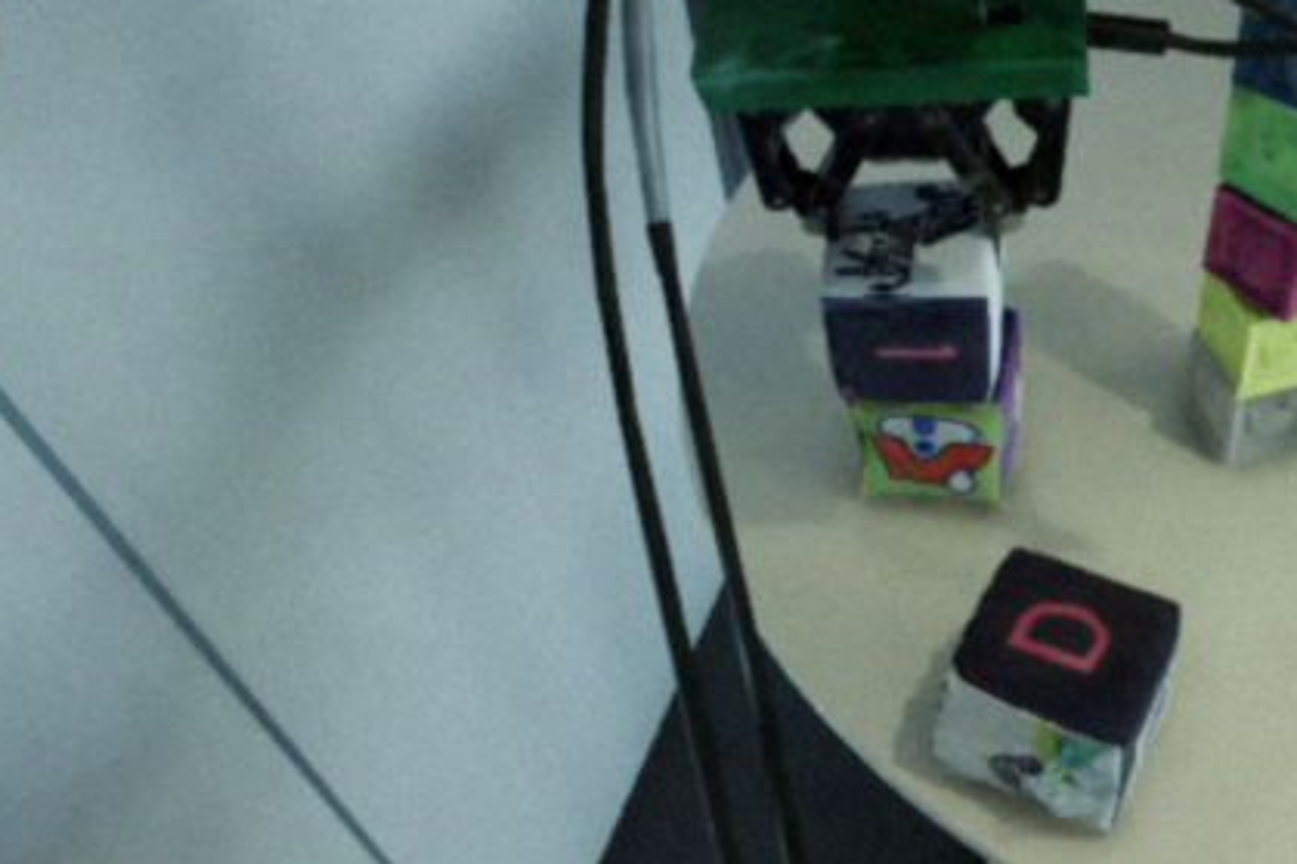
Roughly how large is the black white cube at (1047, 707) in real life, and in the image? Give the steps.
True size ~ 10.2 cm
Endpoints: (1014, 792), (1101, 574)
Apparent size = sqrt((1101 - 1014)**2 + (792 - 574)**2) = 235 px
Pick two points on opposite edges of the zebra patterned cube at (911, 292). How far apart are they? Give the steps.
True size ~ 10.4 cm
Endpoints: (911, 183), (911, 401)
Apparent size = 401 - 183 = 218 px
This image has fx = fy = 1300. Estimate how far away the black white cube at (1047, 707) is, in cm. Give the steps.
Distance from the camera = focal length * true size / apparent size = 1300 * 10.2 / 235 = 56.4 cm
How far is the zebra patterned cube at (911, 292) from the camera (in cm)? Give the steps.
Distance from the camera = focal length * true size / apparent size = 1300 * 10.4 / 218 = 62.0 cm
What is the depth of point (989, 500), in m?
0.697
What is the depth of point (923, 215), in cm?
60.6
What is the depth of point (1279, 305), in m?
0.626
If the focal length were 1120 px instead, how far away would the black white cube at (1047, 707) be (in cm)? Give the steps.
Distance from the camera = focal length * true size / apparent size = 1120 * 10.2 / 235 = 48.6 cm
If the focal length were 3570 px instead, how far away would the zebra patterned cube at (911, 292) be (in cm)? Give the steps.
Distance from the camera = focal length * true size / apparent size = 3570 * 10.4 / 218 = 170.3 cm
